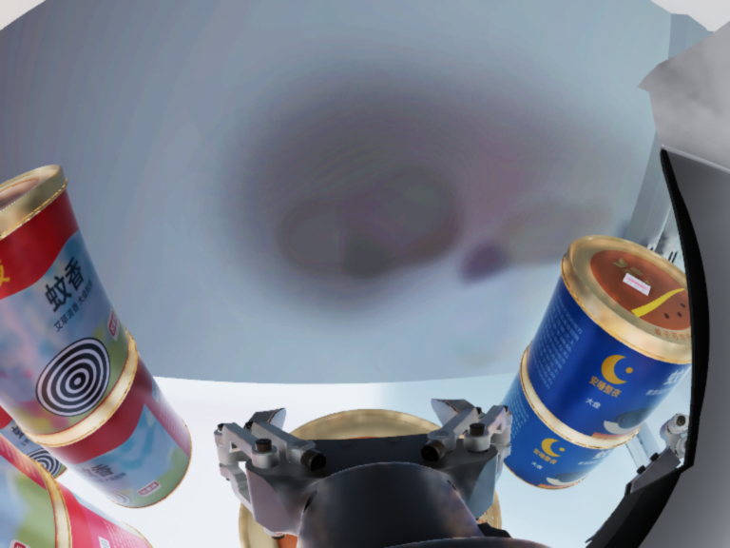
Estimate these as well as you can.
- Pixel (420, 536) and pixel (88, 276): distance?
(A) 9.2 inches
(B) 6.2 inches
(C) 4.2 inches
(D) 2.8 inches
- A
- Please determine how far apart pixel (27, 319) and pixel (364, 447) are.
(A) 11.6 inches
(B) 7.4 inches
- B
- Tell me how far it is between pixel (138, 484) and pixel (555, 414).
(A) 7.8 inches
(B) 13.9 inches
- B
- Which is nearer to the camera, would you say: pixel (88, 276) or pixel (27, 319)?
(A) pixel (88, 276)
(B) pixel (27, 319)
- B
